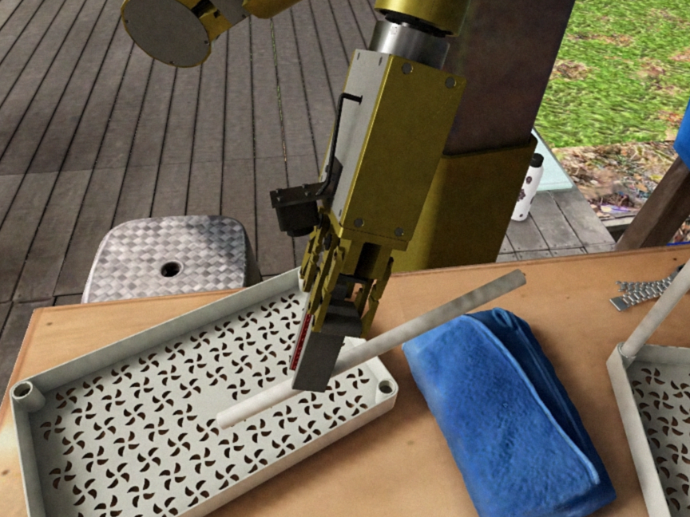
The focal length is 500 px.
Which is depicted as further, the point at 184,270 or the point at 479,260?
the point at 184,270

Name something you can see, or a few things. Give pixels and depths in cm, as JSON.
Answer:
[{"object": "silver wristwatch", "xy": [649, 289], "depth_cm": 53.2}, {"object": "blue folded towel", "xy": [503, 455], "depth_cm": 37.9}, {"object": "white shelf panel", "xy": [682, 363], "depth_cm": 46.9}, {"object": "white tube", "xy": [503, 282], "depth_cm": 34.4}]

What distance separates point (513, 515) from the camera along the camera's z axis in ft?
1.188

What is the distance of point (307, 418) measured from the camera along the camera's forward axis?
1.409 feet

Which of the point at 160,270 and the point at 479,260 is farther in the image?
the point at 160,270

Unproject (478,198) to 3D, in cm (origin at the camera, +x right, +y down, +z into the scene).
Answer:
(18.0, -8.1, 66.8)

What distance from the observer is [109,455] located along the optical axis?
406mm

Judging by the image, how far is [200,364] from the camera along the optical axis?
464 millimetres

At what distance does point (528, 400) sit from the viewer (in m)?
0.399

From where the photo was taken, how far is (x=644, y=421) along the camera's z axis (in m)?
0.432

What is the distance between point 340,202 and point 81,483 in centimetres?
31.1

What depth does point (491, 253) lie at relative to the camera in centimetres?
76.6

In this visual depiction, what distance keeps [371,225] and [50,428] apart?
0.342 meters

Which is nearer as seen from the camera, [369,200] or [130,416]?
[369,200]

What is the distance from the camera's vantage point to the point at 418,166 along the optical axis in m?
0.254

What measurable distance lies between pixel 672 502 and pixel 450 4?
0.402 meters

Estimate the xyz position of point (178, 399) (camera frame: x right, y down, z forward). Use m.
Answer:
(-0.145, 0.123, 0.440)

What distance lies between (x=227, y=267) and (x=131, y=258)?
176mm
